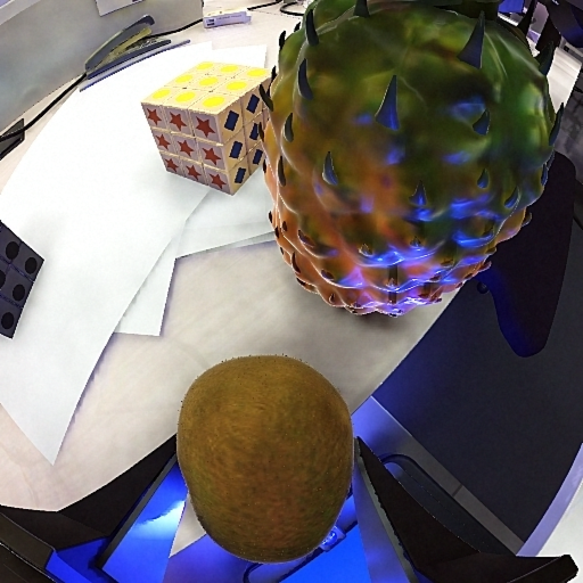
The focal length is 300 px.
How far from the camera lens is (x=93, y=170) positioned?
182mm

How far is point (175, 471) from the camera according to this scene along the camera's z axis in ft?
0.246

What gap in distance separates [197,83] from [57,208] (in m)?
0.139

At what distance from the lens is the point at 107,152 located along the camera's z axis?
0.627ft

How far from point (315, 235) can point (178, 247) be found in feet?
0.318

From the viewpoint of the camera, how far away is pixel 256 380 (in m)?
0.076

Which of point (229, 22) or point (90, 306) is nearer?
point (90, 306)

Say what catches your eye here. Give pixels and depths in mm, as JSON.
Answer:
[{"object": "white paper sheet", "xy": [142, 310], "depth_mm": 136}, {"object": "loose sheet", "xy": [235, 233], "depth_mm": 154}, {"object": "brown kiwi", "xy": [259, 469], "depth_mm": 61}]

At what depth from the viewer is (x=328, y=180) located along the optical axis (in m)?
0.061

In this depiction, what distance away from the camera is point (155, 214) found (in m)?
0.160

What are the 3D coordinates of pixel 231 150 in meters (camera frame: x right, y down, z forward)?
(-0.031, -0.072, 0.139)

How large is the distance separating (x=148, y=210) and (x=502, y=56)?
0.594 ft

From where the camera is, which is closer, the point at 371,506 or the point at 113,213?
the point at 371,506

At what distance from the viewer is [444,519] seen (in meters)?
0.532

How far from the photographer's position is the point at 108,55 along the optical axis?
26.9cm

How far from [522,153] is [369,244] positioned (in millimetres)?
43

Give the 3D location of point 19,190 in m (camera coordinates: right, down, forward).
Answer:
(-0.250, -0.093, 0.181)

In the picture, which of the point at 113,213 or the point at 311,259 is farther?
the point at 113,213
